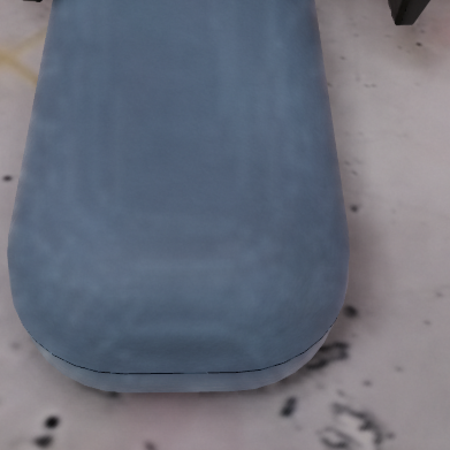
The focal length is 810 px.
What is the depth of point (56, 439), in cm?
14.2
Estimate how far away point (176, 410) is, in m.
0.146
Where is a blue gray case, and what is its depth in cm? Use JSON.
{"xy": [198, 22], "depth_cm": 16.1}
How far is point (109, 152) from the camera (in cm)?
13.8
